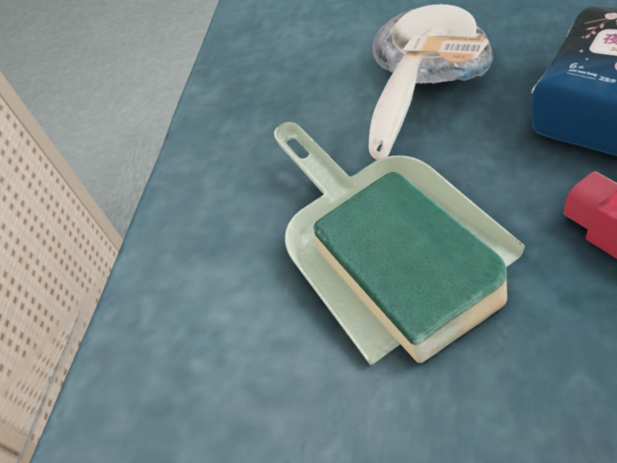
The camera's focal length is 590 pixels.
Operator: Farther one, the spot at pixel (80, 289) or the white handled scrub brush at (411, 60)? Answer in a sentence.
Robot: As for the spot at pixel (80, 289) and the white handled scrub brush at (411, 60), the farther away is the spot at pixel (80, 289).
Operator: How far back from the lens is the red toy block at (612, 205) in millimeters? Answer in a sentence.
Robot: From the viewpoint of this photo, the red toy block at (612, 205) is 349 mm away.
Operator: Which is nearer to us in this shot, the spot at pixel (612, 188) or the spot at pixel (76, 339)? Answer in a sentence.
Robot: When the spot at pixel (612, 188) and the spot at pixel (76, 339) are compared by distance to the camera, the closer is the spot at pixel (612, 188).
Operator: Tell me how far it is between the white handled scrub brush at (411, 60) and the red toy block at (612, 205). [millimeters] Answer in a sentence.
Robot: The distance from the white handled scrub brush at (411, 60) to the red toy block at (612, 205) is 172 mm.
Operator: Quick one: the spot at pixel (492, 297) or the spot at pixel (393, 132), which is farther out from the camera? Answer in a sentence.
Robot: Of the spot at pixel (393, 132) and the spot at pixel (492, 297), the more distant from the viewpoint is the spot at pixel (393, 132).
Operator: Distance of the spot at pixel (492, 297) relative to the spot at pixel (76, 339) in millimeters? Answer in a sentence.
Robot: distance from the spot at pixel (76, 339) to the spot at pixel (492, 297) is roughly 868 mm
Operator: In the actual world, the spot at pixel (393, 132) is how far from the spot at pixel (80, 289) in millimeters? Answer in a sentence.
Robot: Going straight from the spot at pixel (393, 132) to the spot at pixel (80, 289) covers 832 mm.
